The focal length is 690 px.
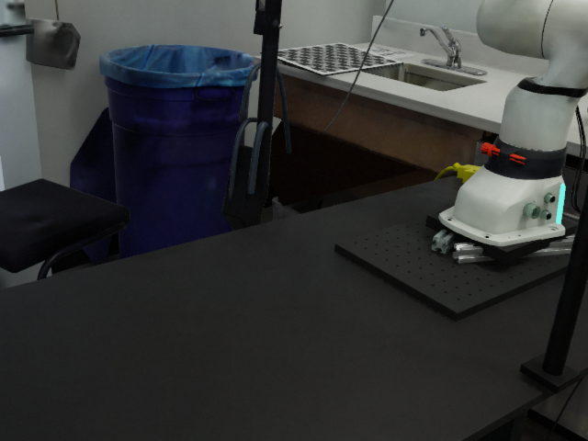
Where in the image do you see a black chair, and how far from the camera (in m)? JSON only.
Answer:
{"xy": [54, 216], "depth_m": 2.049}

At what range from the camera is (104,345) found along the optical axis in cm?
90.0

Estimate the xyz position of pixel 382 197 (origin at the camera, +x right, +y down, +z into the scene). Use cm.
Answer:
(18.5, -4.9, 143.5)

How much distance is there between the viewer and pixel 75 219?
6.688 feet

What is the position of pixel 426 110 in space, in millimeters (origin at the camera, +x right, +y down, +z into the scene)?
(367, -304, 1901)

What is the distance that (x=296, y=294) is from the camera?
1.05m

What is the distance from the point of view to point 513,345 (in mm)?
946

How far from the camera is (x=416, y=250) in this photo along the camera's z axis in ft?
3.85

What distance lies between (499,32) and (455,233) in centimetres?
33.6

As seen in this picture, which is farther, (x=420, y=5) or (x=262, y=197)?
(x=420, y=5)

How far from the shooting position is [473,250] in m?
1.12

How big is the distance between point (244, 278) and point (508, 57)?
64.55 inches

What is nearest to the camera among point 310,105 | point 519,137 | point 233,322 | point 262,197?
point 233,322

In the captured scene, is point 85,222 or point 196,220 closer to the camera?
point 85,222

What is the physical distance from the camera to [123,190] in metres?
2.44

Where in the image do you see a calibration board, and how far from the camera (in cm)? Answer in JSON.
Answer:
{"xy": [341, 62], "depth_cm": 230.1}

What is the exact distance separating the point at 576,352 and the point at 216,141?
1614 mm

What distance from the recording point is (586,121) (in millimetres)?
1801

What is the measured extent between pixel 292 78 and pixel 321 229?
3.740ft
